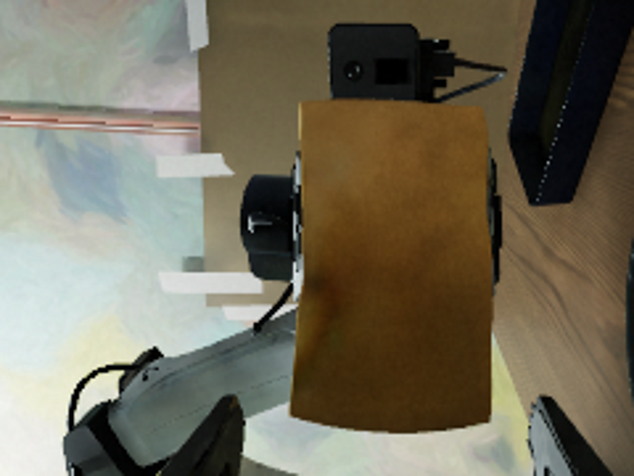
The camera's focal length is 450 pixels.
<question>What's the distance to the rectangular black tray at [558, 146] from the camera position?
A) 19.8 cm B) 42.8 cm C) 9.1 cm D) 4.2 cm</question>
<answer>B</answer>
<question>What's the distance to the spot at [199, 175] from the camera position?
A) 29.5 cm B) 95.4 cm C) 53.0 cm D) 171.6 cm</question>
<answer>B</answer>
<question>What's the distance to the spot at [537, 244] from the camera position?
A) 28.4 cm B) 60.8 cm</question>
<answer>B</answer>
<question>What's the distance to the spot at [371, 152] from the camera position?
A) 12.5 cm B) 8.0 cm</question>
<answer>A</answer>
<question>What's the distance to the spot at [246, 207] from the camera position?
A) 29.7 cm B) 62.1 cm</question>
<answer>A</answer>
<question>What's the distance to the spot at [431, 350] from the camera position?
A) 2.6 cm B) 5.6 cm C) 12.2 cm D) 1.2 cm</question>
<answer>C</answer>
